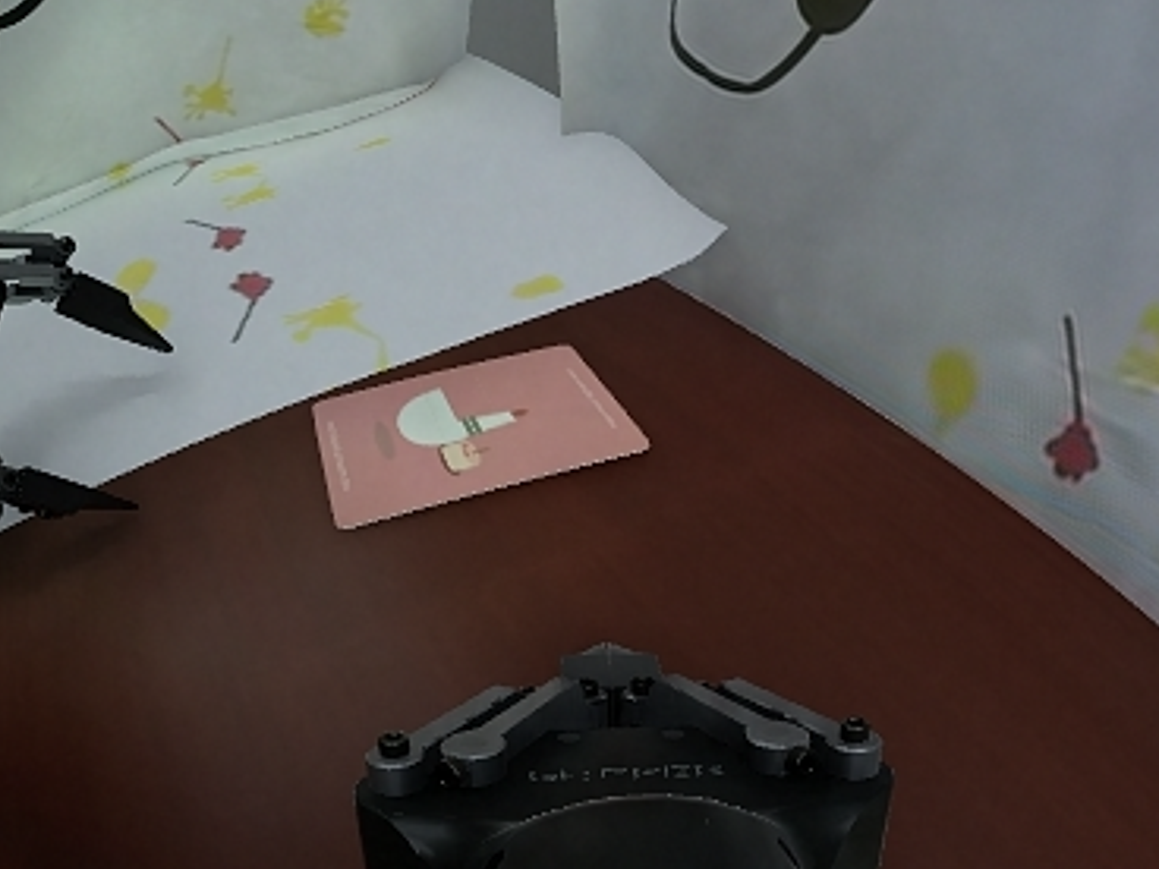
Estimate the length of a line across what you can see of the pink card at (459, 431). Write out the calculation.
Actual size ≈ 13.2 cm
Edge pixels: (324, 467), (607, 392)
Size in the image = √((607 - 324)² + (467 - 392)²) = 293 px
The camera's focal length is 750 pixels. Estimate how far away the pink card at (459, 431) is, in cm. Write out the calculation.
Distance from the camera = focal length · actual size / size in the image = 750 · 13.2 / 293 = 33.8 cm
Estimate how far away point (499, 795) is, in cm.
11.6
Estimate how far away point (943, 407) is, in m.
0.306
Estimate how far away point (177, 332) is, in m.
0.335
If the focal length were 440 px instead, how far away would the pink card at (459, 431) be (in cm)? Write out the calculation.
Distance from the camera = focal length · actual size / size in the image = 440 · 13.2 / 293 = 19.8 cm
